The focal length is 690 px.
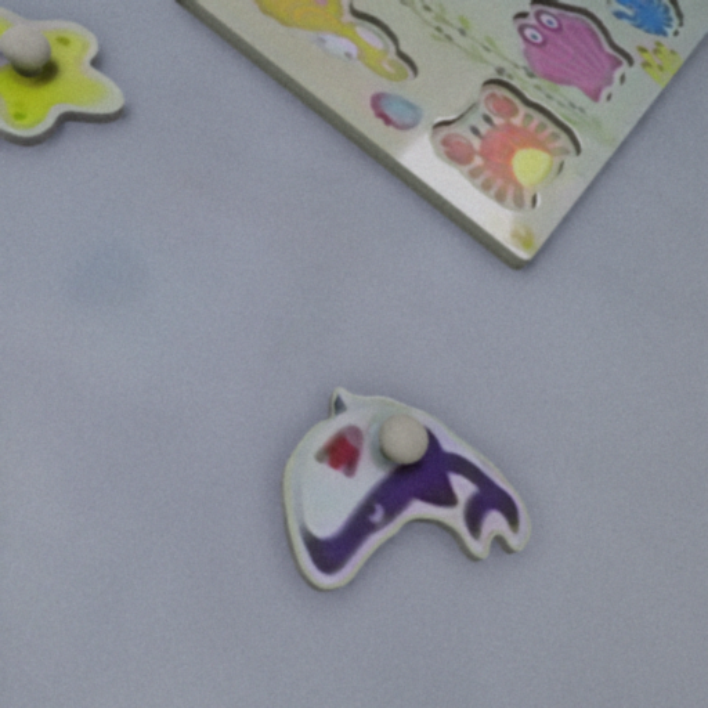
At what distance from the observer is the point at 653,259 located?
0.25 meters

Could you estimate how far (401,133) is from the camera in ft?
0.76

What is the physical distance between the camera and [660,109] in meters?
0.30

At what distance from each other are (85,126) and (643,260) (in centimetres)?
19.2

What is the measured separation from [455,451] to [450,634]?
45 millimetres

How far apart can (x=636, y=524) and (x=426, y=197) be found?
11.9 centimetres

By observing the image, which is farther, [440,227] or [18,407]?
[440,227]

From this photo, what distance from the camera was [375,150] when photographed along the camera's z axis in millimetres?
227

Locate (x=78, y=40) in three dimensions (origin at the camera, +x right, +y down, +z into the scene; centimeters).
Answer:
(-8.2, -9.3, 20.7)

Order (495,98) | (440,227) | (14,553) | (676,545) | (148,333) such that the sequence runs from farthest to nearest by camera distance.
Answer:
(495,98) > (440,227) > (676,545) > (148,333) > (14,553)

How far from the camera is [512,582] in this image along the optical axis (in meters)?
0.18

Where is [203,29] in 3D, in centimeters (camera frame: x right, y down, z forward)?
(-5.0, -10.9, 23.3)

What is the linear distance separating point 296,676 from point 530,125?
0.681 ft

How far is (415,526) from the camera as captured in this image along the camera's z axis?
0.573 feet

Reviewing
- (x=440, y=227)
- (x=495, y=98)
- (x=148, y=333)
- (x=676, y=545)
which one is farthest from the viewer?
(x=495, y=98)

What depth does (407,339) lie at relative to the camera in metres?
0.20

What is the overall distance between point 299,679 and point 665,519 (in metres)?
0.12

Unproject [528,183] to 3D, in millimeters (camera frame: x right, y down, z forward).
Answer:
(62, -60, 246)

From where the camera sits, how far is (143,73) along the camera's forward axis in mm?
215

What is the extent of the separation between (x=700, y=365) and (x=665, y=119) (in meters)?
0.12

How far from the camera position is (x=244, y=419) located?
0.567ft

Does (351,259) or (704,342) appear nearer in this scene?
(351,259)

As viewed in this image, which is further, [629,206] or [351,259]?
[629,206]
